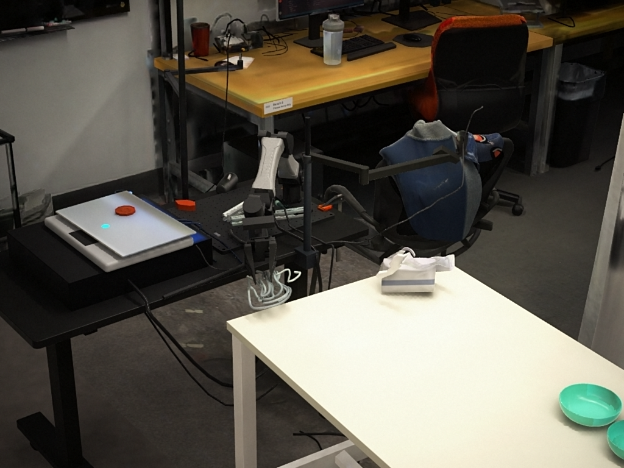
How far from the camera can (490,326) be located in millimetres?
3070

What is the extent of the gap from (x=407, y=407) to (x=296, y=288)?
1.19 m

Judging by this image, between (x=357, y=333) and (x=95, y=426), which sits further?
(x=95, y=426)

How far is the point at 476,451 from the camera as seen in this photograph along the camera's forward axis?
8.389ft

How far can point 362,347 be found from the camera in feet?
9.73

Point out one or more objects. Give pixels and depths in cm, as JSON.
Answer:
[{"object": "teal bowl", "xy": [576, 406], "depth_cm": 271.5}, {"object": "coiled grey cable", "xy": [260, 299], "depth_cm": 308.3}, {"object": "silver laptop", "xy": [102, 242], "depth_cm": 320.2}]

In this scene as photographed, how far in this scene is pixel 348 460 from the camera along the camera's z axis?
11.107 ft

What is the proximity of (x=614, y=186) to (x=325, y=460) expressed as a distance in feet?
3.96

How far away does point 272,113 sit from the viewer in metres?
4.67

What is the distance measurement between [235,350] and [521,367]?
790 mm

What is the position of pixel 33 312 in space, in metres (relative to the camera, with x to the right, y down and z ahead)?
(-0.789, 0.222, 3.113)

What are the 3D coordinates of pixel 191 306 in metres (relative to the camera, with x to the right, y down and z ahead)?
(-0.508, 0.307, 4.636)

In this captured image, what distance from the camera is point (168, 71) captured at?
3870 mm

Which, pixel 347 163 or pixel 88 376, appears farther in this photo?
pixel 88 376

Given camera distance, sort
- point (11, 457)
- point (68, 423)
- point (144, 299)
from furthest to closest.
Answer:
point (11, 457), point (68, 423), point (144, 299)

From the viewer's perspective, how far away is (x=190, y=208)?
3705 millimetres

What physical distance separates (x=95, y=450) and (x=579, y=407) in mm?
1764

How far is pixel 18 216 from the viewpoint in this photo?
4761 millimetres
